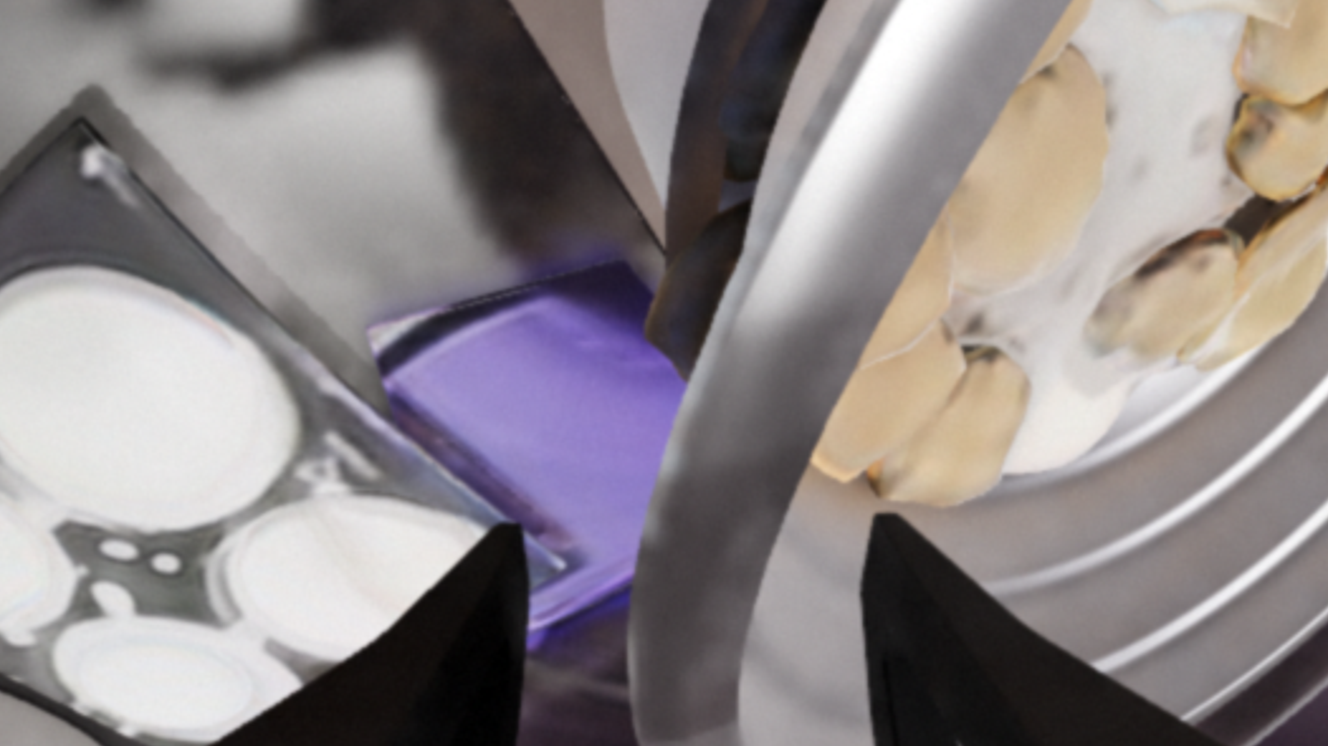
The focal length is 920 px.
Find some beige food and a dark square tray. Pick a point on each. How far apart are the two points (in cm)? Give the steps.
Beige food: at (967, 456), depth ≈ 24.8 cm
Dark square tray: at (122, 550), depth ≈ 32.5 cm
Difference in the image plane ≈ 32.9 cm
Depth difference = 32.5 - 24.8 = 7.7 cm
Distance = √(difference in the image plane² + depth difference²) = √(32.9² + 7.7²) = 33.8 cm
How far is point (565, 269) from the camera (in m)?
0.364
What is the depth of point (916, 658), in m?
0.085
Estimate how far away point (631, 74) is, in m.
0.254
